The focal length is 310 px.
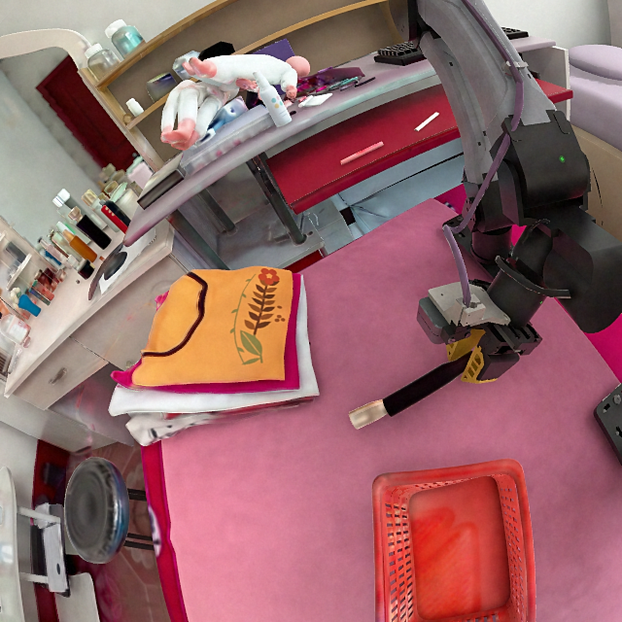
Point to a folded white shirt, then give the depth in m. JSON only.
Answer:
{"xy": [144, 401], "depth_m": 0.402}

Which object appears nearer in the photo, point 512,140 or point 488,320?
point 512,140

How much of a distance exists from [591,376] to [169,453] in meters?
0.645

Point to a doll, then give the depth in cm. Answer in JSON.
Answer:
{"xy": [205, 96], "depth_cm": 56.4}

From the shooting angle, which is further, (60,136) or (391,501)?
(60,136)

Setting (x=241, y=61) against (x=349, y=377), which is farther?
(x=241, y=61)

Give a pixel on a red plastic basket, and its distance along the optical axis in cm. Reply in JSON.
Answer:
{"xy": [464, 497], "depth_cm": 27.1}

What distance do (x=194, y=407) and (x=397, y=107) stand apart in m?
0.689

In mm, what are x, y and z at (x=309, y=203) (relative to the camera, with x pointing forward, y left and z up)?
(463, 2, 167)

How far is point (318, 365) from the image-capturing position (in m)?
0.450

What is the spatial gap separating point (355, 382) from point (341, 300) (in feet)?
0.477

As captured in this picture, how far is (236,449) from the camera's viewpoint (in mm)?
421

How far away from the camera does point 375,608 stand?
6.80 inches

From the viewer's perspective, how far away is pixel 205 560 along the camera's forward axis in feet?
1.077

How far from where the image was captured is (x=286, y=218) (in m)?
0.687

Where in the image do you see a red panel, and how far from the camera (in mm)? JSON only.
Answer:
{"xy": [322, 166], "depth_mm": 501}

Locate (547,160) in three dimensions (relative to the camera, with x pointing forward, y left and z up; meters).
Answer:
(0.173, -0.184, 0.117)

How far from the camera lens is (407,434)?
0.342m

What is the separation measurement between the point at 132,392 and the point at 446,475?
430 mm

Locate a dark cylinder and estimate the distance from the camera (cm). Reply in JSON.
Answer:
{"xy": [391, 403], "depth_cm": 33.4}

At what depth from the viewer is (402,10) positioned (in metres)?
0.218

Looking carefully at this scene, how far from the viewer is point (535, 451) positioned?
262 mm

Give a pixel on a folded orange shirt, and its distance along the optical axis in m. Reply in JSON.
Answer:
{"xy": [222, 317], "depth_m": 0.442}
